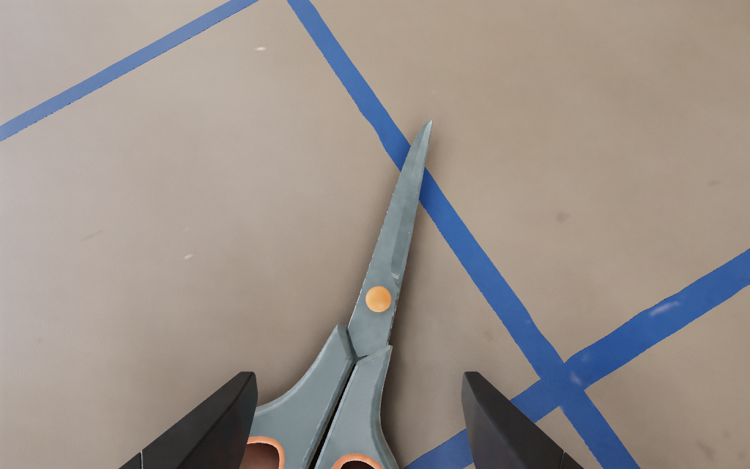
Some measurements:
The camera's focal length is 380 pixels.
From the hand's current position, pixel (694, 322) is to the right.
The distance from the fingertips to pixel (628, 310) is 104 mm.
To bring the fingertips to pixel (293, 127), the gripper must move 35 mm left, 68 mm up and 97 mm forward.
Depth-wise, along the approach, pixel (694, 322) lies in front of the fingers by 27 mm.
